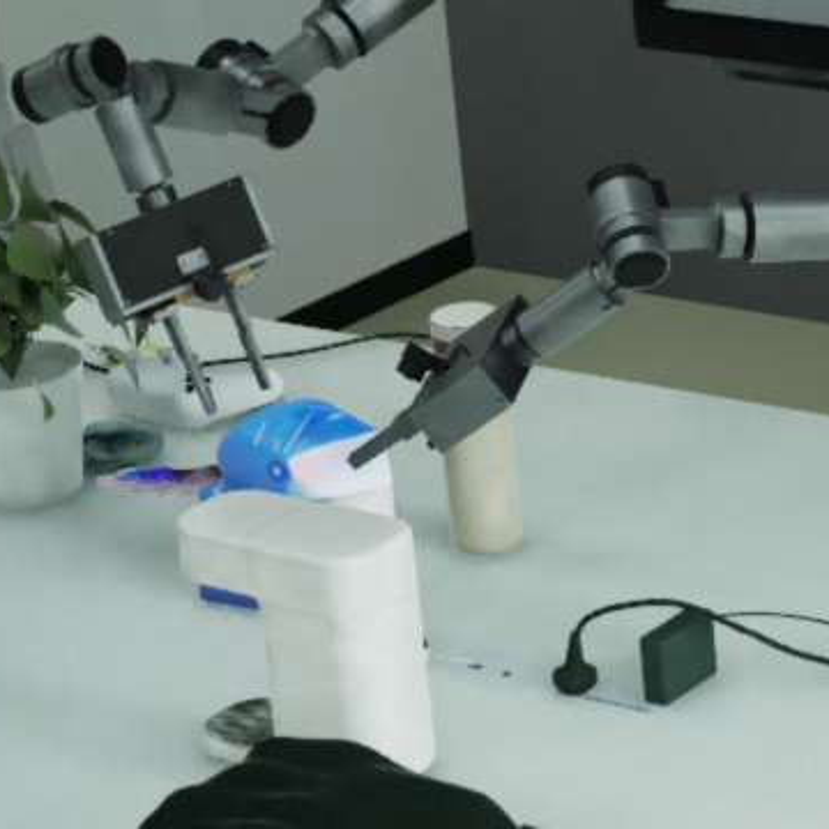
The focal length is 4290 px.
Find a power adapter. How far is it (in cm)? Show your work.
Location: (694, 652)
Edges: (674, 615), (682, 694)
Span in the image = √((682 − 674)² + (694 − 615)²) = 79 px
Actual span ≈ 6.5 cm
Distance = focal length × actual span ÷ span in the image = 4290 × 6.5 ÷ 79 = 353.0 cm
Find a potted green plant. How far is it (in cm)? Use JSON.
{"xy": [17, 445], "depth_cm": 400.4}
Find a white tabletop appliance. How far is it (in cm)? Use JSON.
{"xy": [360, 627], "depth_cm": 333.6}
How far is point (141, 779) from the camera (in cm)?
346.4
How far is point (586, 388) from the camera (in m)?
4.204
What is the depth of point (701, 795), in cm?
334.6
